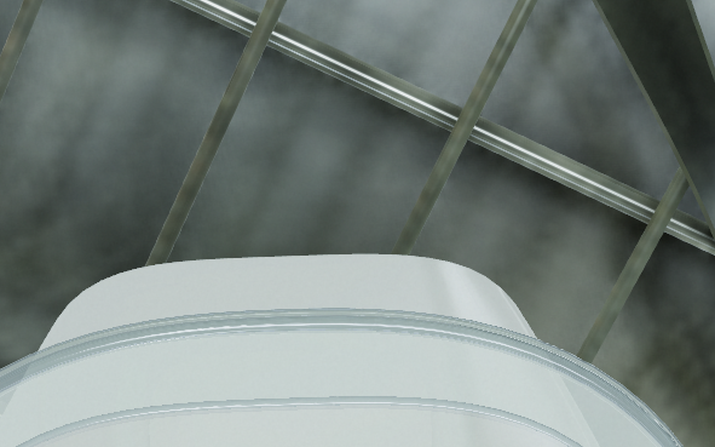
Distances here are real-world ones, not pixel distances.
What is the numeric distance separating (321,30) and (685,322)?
6.6 centimetres

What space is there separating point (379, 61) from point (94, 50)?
3.8cm

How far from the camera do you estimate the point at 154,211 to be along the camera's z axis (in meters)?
0.220

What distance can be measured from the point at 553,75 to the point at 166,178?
5.4 cm

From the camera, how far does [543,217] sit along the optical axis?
0.725 feet

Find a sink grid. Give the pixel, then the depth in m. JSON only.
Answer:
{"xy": [568, 170], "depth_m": 0.196}

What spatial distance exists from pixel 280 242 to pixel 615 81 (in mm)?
51

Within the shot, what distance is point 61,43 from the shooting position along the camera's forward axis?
212 millimetres

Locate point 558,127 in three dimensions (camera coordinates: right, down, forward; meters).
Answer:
(0.027, -0.013, 0.217)

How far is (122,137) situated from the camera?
0.709 ft

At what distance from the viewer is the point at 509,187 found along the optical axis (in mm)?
219

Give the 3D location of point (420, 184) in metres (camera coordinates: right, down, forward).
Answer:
(0.009, -0.005, 0.219)

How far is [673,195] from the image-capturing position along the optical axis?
195 mm

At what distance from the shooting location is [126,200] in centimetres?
21.9

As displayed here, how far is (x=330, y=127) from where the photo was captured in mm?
216
